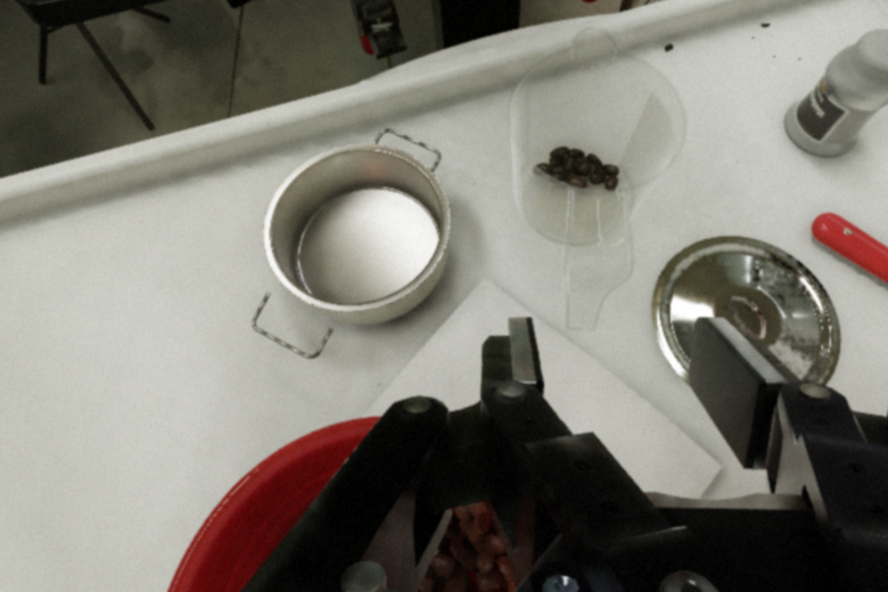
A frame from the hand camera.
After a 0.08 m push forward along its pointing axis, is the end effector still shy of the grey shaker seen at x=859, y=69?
Yes
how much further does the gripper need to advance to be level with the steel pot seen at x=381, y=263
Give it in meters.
0.168 m
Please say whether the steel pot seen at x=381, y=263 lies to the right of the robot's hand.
No
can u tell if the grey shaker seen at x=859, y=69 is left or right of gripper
Right
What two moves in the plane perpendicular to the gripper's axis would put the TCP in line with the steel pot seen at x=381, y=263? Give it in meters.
0.091 m to the left, 0.030 m down
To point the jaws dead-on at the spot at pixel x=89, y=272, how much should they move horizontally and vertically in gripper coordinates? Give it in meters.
0.256 m to the left, 0.036 m down
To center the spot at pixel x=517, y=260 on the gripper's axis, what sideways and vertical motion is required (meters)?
0.015 m to the left, 0.029 m down
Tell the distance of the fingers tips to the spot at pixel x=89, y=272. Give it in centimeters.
30.8 cm
